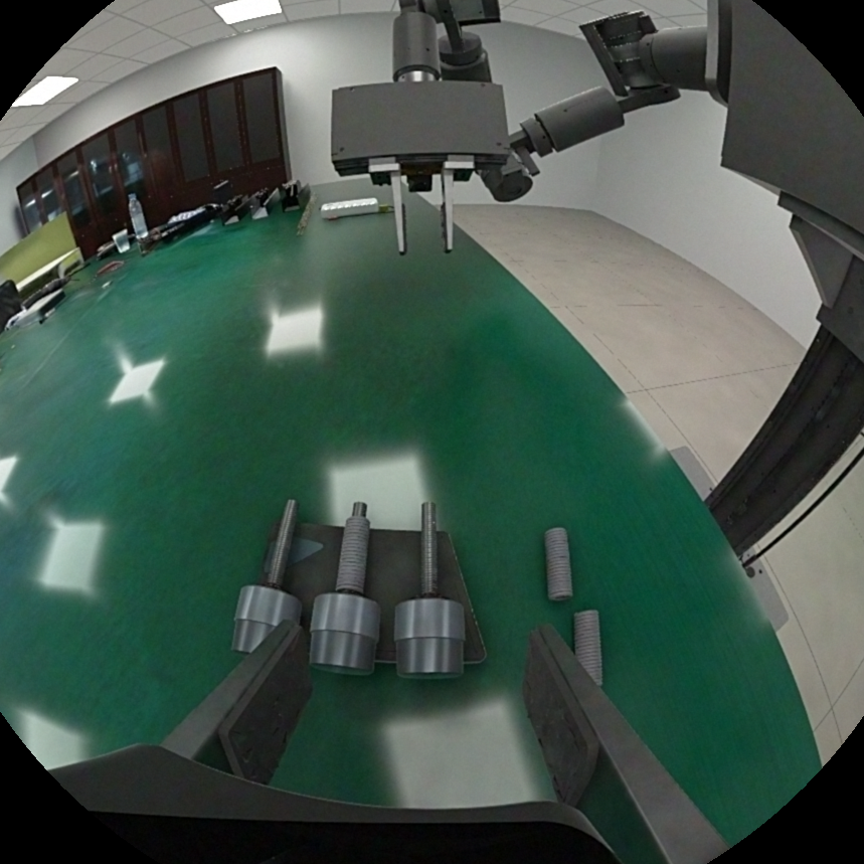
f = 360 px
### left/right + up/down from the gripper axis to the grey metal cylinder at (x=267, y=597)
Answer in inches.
Move 2.8 inches to the left and 0.5 inches down.

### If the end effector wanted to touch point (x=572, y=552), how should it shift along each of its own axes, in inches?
In the end effector's own frame, reaching point (x=572, y=552) takes a move of 3.5 inches to the right, 0.4 inches down and 4.7 inches forward.

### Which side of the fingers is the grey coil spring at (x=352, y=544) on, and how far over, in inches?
It's 1.4 inches to the left.

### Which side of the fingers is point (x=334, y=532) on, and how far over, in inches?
It's 2.1 inches to the left.

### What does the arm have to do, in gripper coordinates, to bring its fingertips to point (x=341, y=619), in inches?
In the end effector's own frame, reaching point (x=341, y=619) takes a move of 1.4 inches to the left, 0.7 inches down and 2.2 inches forward.

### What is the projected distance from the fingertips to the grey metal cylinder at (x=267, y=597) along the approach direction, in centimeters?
The grey metal cylinder at (x=267, y=597): 6.1 centimeters.

